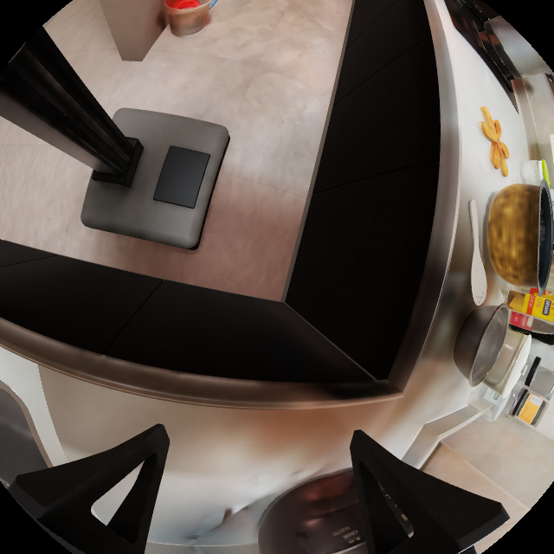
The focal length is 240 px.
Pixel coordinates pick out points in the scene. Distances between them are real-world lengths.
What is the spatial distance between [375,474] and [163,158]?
881 mm

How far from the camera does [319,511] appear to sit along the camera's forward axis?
0.770 feet

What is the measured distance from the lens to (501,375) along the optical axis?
1.110ft

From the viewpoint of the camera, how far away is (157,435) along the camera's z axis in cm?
8.1

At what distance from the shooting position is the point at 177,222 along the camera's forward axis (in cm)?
72.8

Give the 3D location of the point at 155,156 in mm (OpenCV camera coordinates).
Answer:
(-414, -411, 661)

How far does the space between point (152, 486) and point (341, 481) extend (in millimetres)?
392

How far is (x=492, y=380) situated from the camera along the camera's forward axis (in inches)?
14.39

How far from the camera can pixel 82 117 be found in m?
0.259

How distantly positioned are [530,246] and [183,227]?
90.5cm

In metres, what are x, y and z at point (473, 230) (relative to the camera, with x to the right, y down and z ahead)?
(0.355, -0.083, 0.318)

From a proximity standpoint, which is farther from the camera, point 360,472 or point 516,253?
point 516,253

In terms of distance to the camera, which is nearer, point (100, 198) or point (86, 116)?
point (86, 116)

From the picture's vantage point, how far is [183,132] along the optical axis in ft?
2.204

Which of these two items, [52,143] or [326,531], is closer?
[326,531]

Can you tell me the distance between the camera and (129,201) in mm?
664

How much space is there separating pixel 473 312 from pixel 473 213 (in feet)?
0.609
